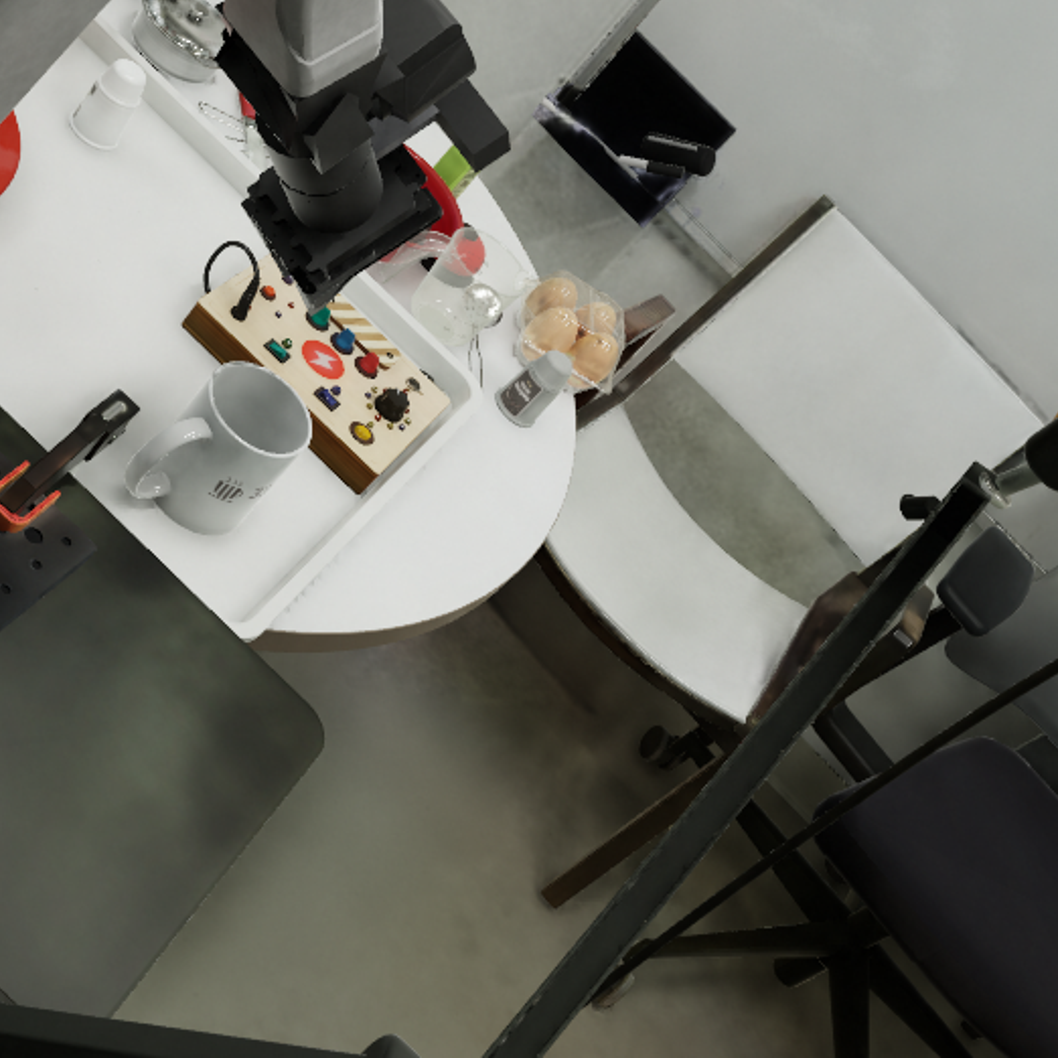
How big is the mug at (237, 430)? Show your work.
Physical size: about 12.5 cm
Endpoints: (165, 514), (283, 379)
Size in pixels = sqrt((283 - 165)^2 + (514 - 379)^2) = 179 px
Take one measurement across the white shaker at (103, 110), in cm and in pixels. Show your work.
Physical size: about 7.7 cm
Endpoints: (86, 143), (130, 61)
Size in pixels = sqrt((130 - 86)^2 + (143 - 61)^2) = 93 px
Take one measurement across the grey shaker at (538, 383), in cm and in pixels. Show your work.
Physical size: about 7.7 cm
Endpoints: (505, 417), (566, 356)
Size in pixels = sqrt((566 - 505)^2 + (417 - 356)^2) = 86 px
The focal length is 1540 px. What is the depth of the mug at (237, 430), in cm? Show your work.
Depth = focal length * physical size / size in pixels = 1540 * 12.5 / 179 = 107.5 cm
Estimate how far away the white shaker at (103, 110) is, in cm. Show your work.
Depth = focal length * physical size / size in pixels = 1540 * 7.7 / 93 = 127.5 cm
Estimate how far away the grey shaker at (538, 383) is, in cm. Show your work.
Depth = focal length * physical size / size in pixels = 1540 * 7.7 / 86 = 137.9 cm
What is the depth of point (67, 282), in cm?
115.6
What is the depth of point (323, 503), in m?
1.169
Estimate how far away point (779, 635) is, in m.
2.087
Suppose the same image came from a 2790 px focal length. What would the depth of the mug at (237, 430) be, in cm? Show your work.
Depth = focal length * physical size / size in pixels = 2790 * 12.5 / 179 = 194.8 cm
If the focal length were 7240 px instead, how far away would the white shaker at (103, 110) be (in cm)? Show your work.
Depth = focal length * physical size / size in pixels = 7240 * 7.7 / 93 = 599.4 cm
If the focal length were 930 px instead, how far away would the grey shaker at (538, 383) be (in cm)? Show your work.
Depth = focal length * physical size / size in pixels = 930 * 7.7 / 86 = 83.3 cm
